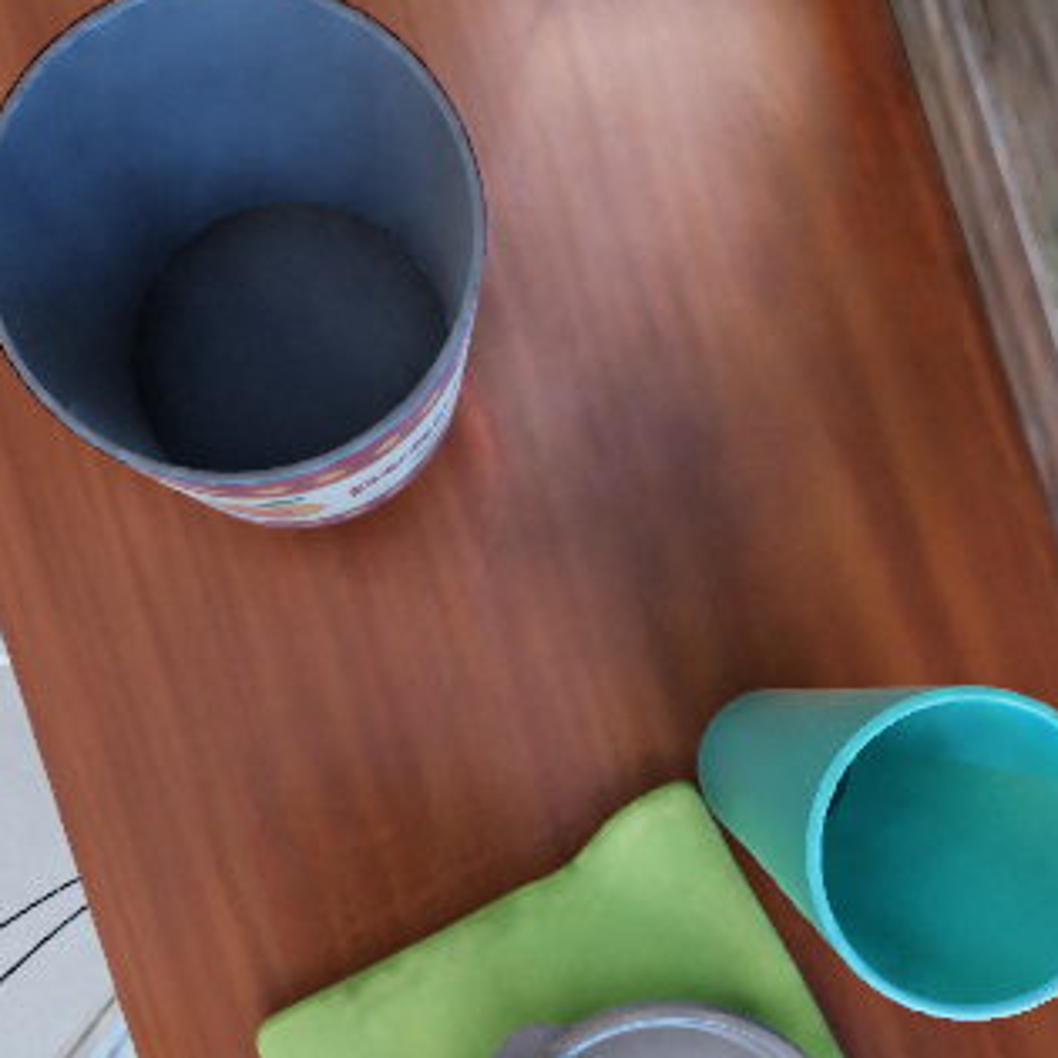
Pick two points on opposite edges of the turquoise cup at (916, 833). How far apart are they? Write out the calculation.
Physical size ≈ 4.0 cm
Endpoints: (916, 685), (916, 1010)
Size in pixels = 1010 − 685 = 325 px
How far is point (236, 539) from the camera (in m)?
0.145
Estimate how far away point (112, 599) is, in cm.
14.5
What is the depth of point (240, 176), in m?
0.133
